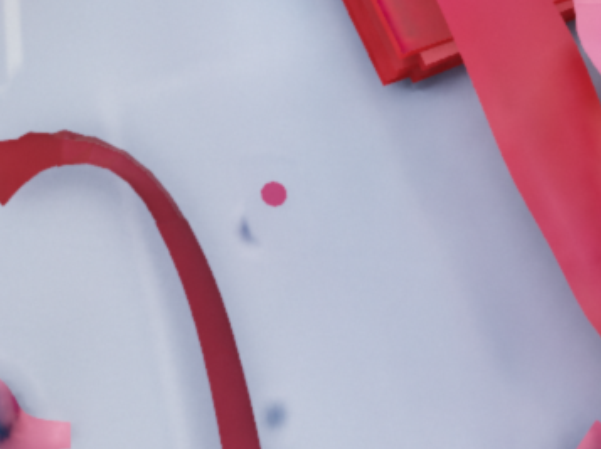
the surface at (366, 401) observed depth (centimetres): 31
the surface at (71, 246) ↔ the surface at (241, 147) distance (centimetres): 4
camera-to-surface at (462, 140) distance (centimetres): 33
